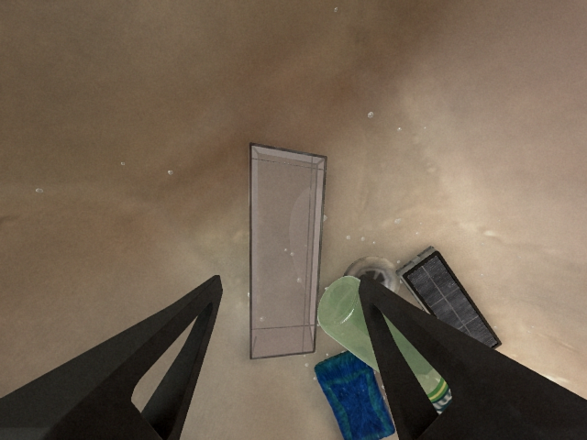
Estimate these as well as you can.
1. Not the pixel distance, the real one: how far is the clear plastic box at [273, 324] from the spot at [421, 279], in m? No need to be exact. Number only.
0.16
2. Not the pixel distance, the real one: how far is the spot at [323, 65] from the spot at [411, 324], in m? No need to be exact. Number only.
0.20
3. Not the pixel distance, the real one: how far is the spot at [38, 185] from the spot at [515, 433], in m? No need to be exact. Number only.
0.23
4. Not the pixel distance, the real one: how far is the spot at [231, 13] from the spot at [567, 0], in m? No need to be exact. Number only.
0.15
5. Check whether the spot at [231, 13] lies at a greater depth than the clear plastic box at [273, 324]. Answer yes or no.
no
